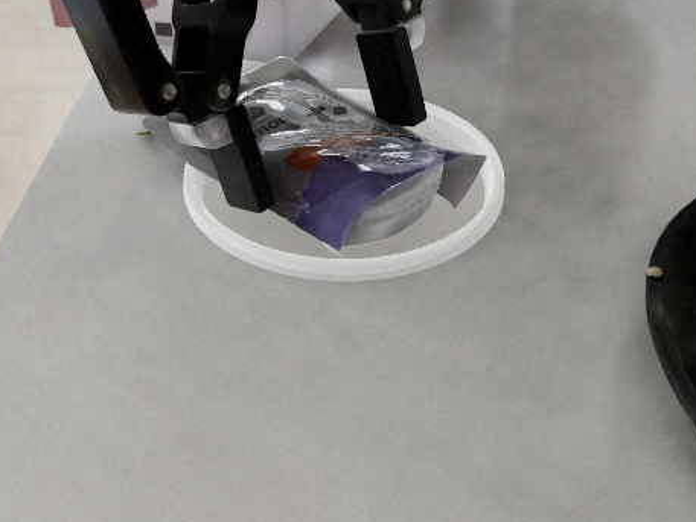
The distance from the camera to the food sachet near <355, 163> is 27.0 cm.
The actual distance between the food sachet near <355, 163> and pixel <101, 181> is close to 10.1 cm.
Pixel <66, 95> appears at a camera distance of 155.0 cm.
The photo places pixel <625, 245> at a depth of 27.8 cm.
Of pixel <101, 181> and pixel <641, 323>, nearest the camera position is pixel <641, 323>.
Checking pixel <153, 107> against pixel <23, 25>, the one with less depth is pixel <153, 107>.
